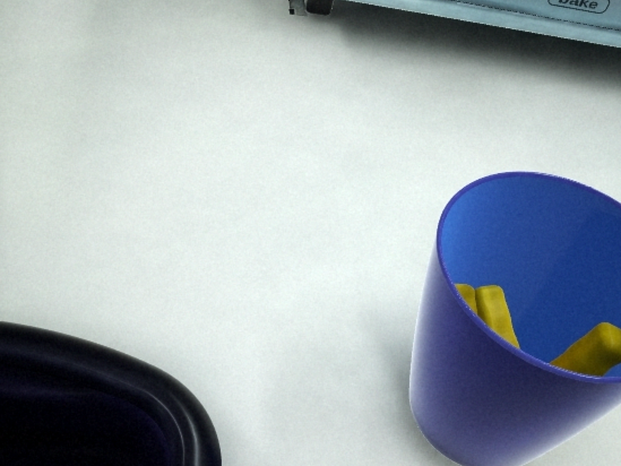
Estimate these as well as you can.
To face the blue cup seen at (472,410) head-on, the hand should translate 2.8 centimeters to the right and 5.9 centimeters down.
Measured against point (1,421) and point (411,281), the gripper tips sit closer to point (1,421).
The distance between the lens and the blue cup is 24.1 centimeters.
In the wrist camera image, the vertical offset of point (293,111) from the gripper's pointing line is 1.8 centimeters up.
Compared with the jaws, point (293,111) is off to the left.
